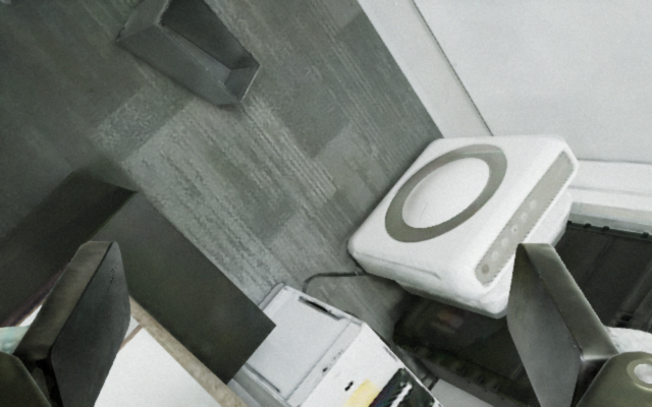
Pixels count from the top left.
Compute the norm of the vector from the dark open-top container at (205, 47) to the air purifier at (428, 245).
2.1 ft
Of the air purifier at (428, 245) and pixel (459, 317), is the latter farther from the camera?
yes
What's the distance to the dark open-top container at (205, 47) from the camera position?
4.5 ft
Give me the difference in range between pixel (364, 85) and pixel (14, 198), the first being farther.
1.3 ft
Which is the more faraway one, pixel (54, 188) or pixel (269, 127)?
pixel (269, 127)
